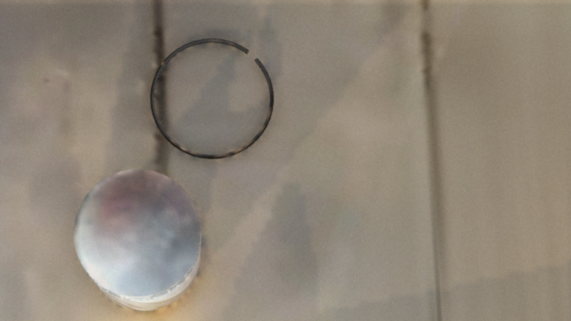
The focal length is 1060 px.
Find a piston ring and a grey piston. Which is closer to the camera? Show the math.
Piston ring: at (166, 136), depth: about 51.1 cm
Grey piston: at (139, 211), depth: about 43.5 cm
Depths: 43.5 < 51.1
Closer to the camera: grey piston
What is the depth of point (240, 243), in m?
0.508
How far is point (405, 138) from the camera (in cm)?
51.4
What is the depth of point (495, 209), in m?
0.510
